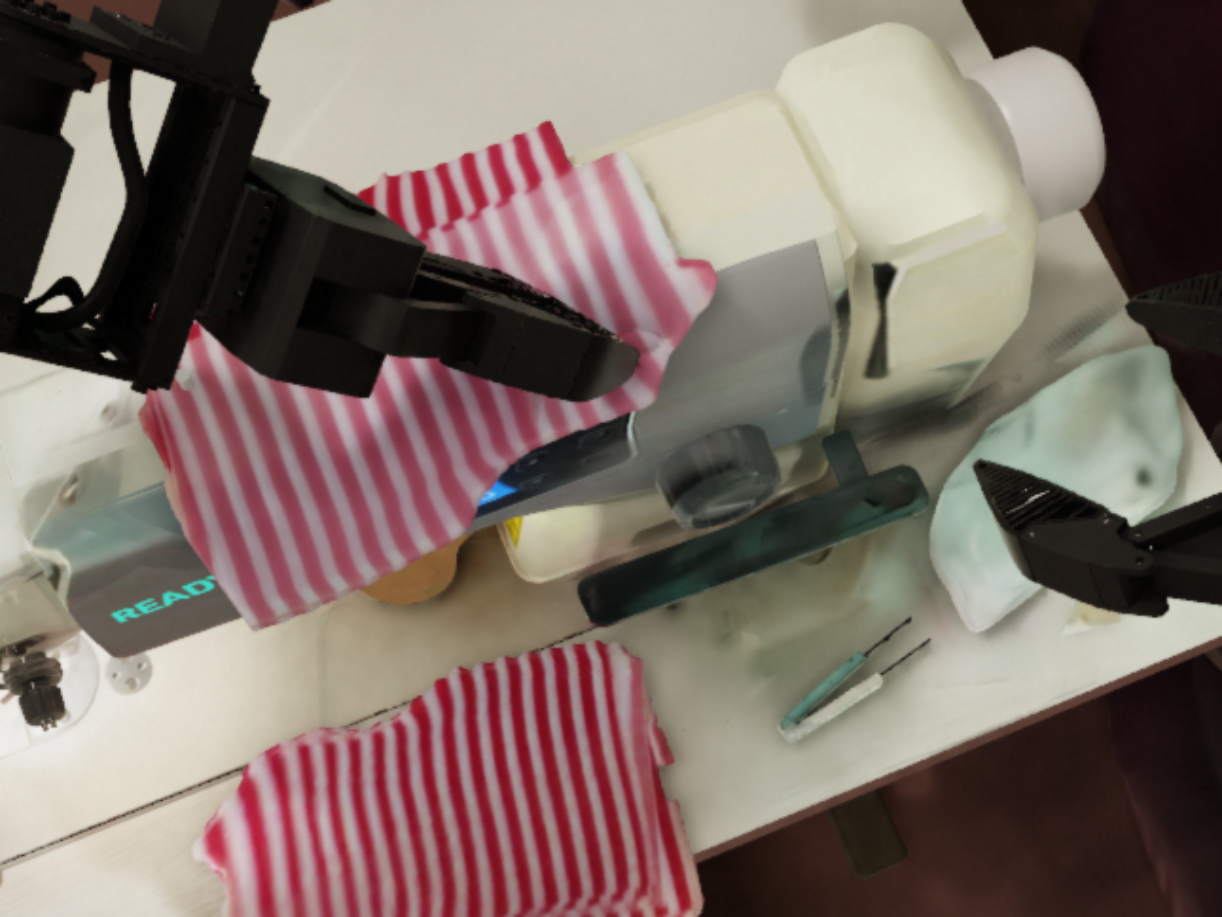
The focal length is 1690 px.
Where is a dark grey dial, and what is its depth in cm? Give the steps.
Pixel: (701, 497)
Opposite edges: (665, 504), (772, 450)
Size in the image = √((772 − 665)² + (504 − 450)²) = 120 px
Physical size ≈ 5.6 cm
Depth = focal length × physical size / size in the image = 1690 × 5.6 / 120 = 78.9 cm
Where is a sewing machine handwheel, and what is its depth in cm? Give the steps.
Pixel: (1054, 107)
Opposite edges: (1011, 55), (1087, 202)
Size in the image = √((1087 − 1011)² + (202 − 55)²) = 165 px
Physical size ≈ 7.5 cm
Depth = focal length × physical size / size in the image = 1690 × 7.5 / 165 = 76.8 cm
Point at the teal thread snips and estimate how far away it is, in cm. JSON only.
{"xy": [840, 705], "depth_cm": 86.4}
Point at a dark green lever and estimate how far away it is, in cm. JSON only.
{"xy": [646, 586], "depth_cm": 82.7}
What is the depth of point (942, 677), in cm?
87.9
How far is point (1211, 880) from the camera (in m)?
1.430
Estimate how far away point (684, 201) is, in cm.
71.4
